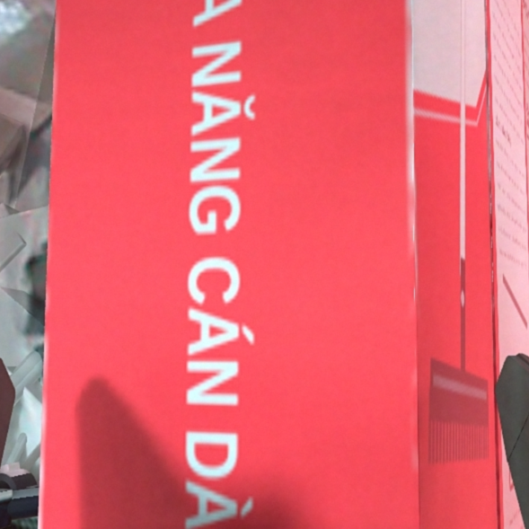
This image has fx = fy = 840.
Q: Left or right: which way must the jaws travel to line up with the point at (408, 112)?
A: right
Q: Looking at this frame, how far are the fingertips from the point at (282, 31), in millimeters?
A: approx. 62 mm
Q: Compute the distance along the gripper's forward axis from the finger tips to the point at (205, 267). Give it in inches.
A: approx. 0.9 in
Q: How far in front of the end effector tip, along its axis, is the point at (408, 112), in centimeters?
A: approx. 3.6 cm
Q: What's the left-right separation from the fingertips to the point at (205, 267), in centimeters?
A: 1.1 cm left
